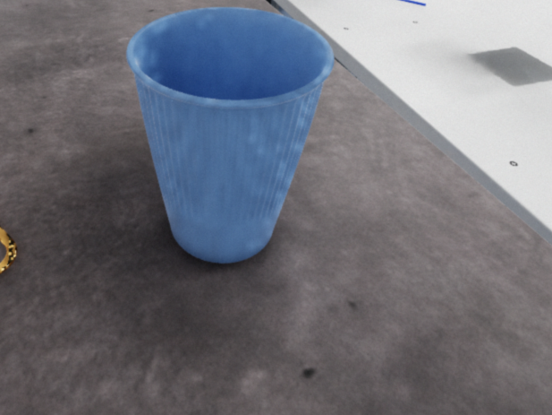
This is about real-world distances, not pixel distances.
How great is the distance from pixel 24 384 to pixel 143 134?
0.565 ft

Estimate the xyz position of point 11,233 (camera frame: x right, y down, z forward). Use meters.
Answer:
(-0.144, 0.014, 0.228)

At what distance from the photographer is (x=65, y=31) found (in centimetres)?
39.3

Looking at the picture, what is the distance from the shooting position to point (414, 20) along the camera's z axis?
0.489 m

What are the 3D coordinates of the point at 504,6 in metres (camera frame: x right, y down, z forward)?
(0.256, -0.233, 0.536)

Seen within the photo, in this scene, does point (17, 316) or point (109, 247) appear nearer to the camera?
point (17, 316)

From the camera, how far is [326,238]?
0.835 ft

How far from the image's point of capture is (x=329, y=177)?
29.0 centimetres

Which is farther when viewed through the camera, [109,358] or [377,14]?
[377,14]

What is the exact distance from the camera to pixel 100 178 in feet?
0.866

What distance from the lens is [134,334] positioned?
0.660 ft

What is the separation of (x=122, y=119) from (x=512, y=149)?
0.277 metres

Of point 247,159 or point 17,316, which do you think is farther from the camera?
point 17,316

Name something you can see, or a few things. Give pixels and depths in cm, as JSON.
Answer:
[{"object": "blue cup", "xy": [221, 76], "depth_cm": 22.4}]

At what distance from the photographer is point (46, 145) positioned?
279 millimetres

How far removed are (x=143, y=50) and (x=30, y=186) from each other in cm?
12.8

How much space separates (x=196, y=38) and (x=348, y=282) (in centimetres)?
14.1

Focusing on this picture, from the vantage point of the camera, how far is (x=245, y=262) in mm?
237
